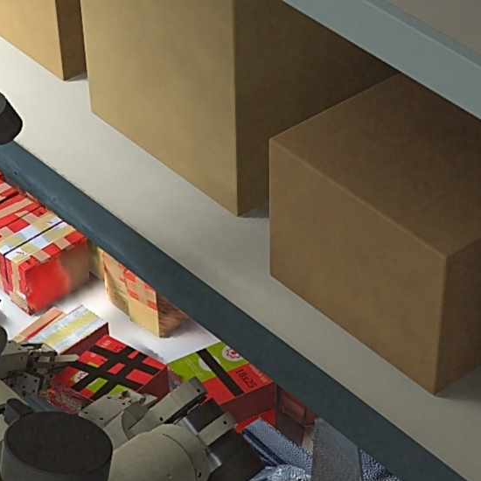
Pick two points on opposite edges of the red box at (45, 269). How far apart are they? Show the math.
Real size ≈ 14.5 cm
Edge pixels: (9, 290), (87, 245)
Size in the image = sqrt((87 - 9)^2 + (290 - 245)^2) = 90 px
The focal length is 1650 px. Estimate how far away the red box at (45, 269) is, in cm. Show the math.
Depth = focal length * real size / size in the image = 1650 * 14.5 / 90 = 265.8 cm
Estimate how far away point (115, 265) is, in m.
2.62
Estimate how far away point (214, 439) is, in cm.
189.3
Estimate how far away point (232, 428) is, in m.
1.92
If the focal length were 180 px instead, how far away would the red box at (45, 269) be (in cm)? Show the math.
Depth = focal length * real size / size in the image = 180 * 14.5 / 90 = 29.0 cm
